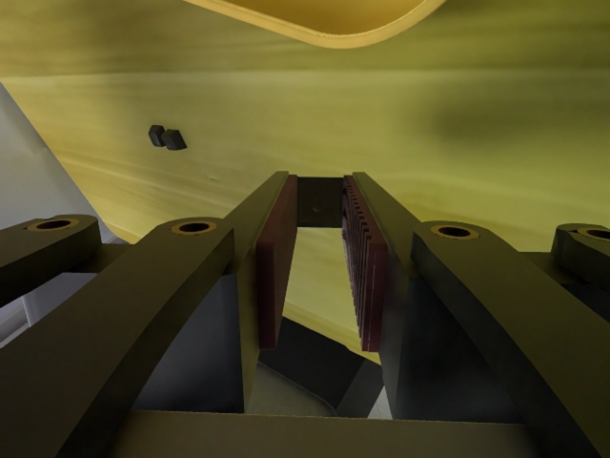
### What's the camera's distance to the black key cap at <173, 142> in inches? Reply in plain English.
Roughly 12.6 inches from the viewpoint.

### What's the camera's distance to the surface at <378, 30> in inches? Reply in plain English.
Roughly 4.1 inches from the viewpoint.

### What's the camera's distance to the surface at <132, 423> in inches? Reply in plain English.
Roughly 0.9 inches from the viewpoint.

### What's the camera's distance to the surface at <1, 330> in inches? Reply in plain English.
Roughly 24.3 inches from the viewpoint.

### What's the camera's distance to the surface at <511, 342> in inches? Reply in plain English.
Roughly 1.0 inches from the viewpoint.

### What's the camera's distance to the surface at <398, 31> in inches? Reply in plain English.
Roughly 4.0 inches from the viewpoint.

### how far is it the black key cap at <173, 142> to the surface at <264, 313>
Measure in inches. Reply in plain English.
~11.5 inches

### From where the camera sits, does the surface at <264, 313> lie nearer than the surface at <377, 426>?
no

